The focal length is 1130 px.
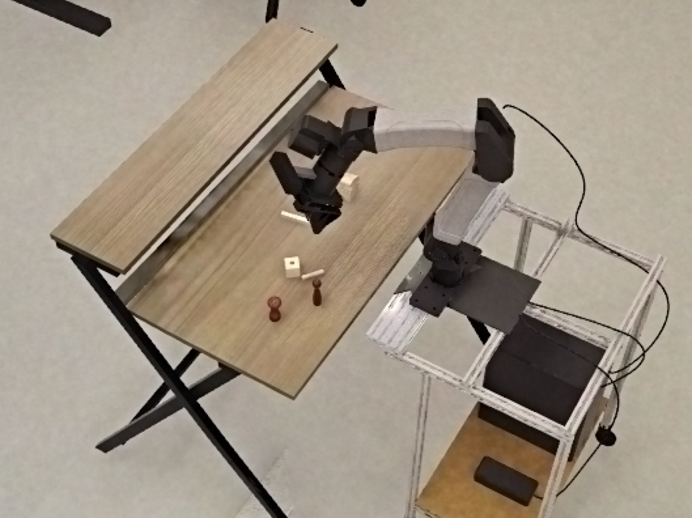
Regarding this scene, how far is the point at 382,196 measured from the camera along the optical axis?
8.082 feet

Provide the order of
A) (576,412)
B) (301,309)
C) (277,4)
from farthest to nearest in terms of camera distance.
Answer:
(277,4), (301,309), (576,412)

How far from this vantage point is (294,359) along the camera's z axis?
85.77 inches

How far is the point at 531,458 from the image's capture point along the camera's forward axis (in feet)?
8.76

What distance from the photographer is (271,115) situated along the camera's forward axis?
2.44 meters

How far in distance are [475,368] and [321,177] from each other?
47.8 centimetres

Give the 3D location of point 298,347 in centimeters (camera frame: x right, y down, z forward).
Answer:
(-9.2, 17.2, 219.7)

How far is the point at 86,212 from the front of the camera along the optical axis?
2.24 meters

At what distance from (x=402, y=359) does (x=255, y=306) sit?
31.3 centimetres

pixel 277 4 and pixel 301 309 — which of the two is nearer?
pixel 301 309

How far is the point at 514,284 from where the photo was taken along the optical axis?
2299 millimetres

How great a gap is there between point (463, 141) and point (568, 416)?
33.46 inches

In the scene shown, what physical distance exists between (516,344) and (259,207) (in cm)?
64.7

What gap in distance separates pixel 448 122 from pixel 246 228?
0.61 meters

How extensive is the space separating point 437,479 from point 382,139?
982mm

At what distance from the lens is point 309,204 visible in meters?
2.09

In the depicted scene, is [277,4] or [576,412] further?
[277,4]

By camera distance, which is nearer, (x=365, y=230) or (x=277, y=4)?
(x=365, y=230)

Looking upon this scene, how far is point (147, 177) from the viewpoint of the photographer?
2308 millimetres

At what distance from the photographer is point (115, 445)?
278.4 centimetres

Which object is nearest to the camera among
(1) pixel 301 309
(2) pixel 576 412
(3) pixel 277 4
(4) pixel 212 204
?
(2) pixel 576 412

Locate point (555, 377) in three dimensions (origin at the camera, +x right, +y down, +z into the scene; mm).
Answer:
(458, 259, 2464)

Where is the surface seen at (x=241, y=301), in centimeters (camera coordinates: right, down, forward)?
(-21.1, 8.6, 227.0)
